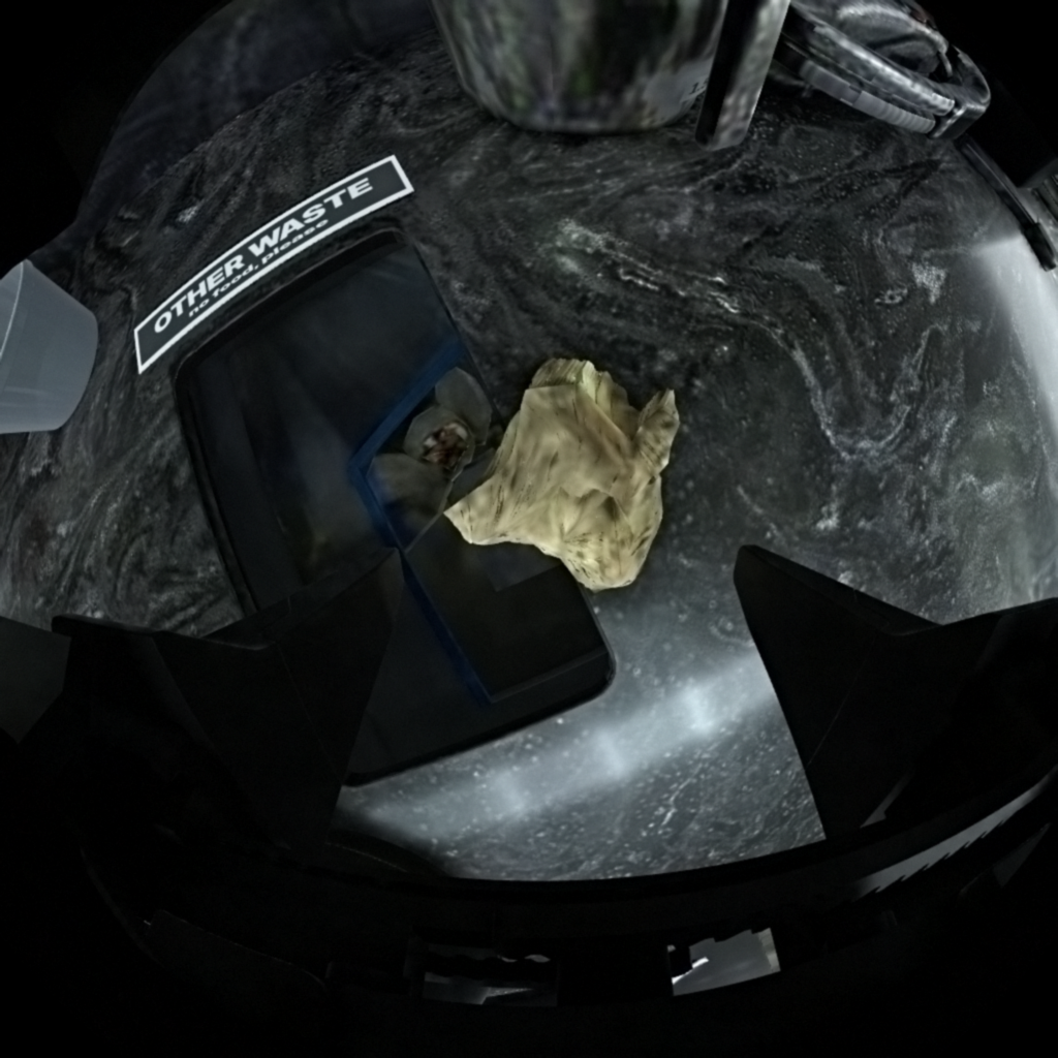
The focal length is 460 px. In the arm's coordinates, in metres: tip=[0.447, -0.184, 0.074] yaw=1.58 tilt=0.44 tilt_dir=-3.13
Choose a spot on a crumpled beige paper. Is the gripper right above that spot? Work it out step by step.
Crumpled beige paper: at (583, 486)
Going straight down, the gripper lands at: (563, 555)
Offset right in the picture ≈ 0.006 m
Offset up in the picture ≈ 0.023 m
Picture right, in the arm's axes = (cos(yaw), sin(yaw)) = (cos(1.58), sin(1.58)) = (-0.009, 1.000)
Picture up, in the arm's axes = (-sin(yaw), cos(yaw)) = (-1.000, -0.009)
Move = offset right × picture right + offset up × picture up = 0.006 × (-0.009, 1.000) + 0.023 × (-1.000, -0.009) = (-0.023, 0.006) m
New position = tip + move = (0.447, -0.184) + (-0.023, 0.006) = (0.424, -0.178) m
Length of the move = √((-0.023)² + 0.006²) = 0.024 m
Lined up (within 0.02 m)? 0.024 ≥ 0.02, so no
